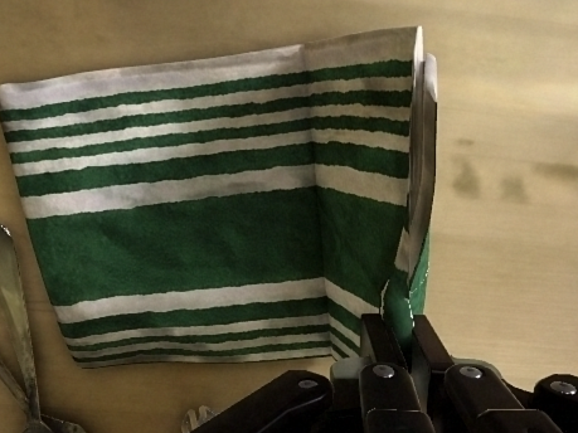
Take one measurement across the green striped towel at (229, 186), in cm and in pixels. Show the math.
Real size ≈ 17.7 cm
Edge pixels: (210, 58), (255, 362)
Size in pixels = √((255 - 210)² + (362 - 58)²) = 307 px
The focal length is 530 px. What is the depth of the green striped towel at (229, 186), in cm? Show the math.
Depth = focal length × real size / size in pixels = 530 × 17.7 / 307 = 30.6 cm
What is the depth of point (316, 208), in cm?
29.8
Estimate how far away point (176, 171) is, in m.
0.287
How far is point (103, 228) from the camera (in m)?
0.296
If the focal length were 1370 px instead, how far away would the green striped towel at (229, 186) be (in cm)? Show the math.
Depth = focal length × real size / size in pixels = 1370 × 17.7 / 307 = 79.0 cm
